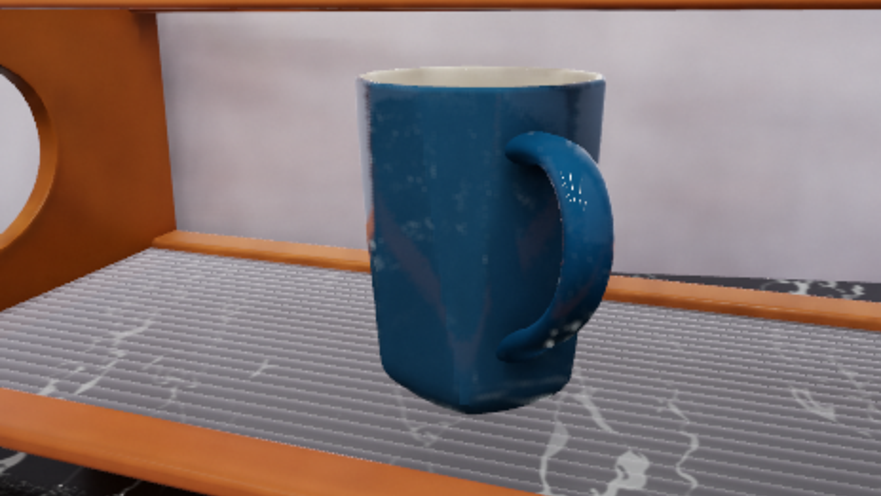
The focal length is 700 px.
The estimated length of the blue mug @ [502, 230] is 13.0 cm.
The camera sees the blue mug @ [502, 230] at a depth of 20.8 cm.
